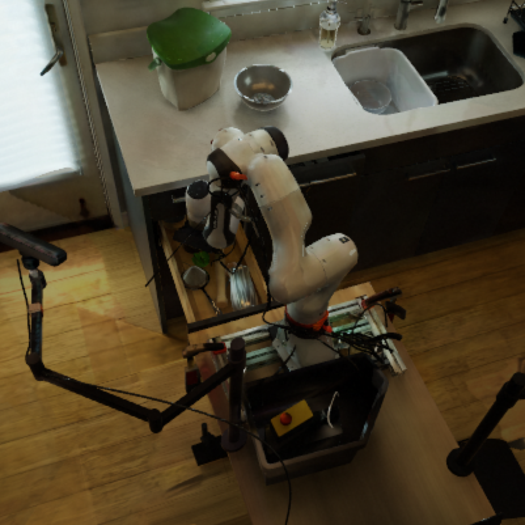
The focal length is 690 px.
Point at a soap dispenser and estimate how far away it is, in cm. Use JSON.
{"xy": [334, 18], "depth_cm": 246.5}
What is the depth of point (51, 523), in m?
2.44
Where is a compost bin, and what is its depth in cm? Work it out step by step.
Position in the image: (181, 64)
Opposite edges: (168, 16), (214, 91)
Apparent size = √((214 - 168)² + (91 - 16)²) = 88 px
Physical size ≈ 27.7 cm
Depth = focal length · physical size / apparent size = 690 · 27.7 / 88 = 217.2 cm
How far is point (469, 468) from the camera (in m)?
1.83
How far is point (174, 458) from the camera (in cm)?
259.4
